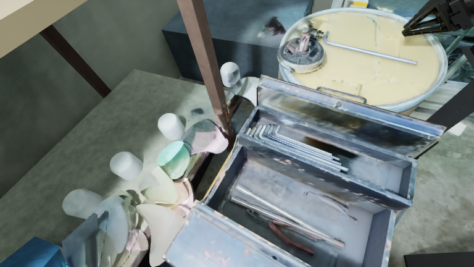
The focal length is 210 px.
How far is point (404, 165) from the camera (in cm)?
43.6
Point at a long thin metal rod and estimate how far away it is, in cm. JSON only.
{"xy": [269, 214], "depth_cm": 51.3}
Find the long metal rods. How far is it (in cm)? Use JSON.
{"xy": [314, 228], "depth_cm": 49.2}
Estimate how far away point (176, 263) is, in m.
0.362
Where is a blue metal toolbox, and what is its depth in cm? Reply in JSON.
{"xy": [284, 179], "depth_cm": 57.3}
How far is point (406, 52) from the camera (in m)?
0.536
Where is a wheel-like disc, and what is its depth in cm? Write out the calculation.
Position in the image: (306, 51)
Edge pixels: (283, 67), (319, 43)
Apparent size = √((319 - 283)² + (67 - 43)²) = 43 px
Actual size ≈ 11.7 cm
Depth = focal length × actual size / apparent size = 210 × 11.7 / 43 = 57.1 cm
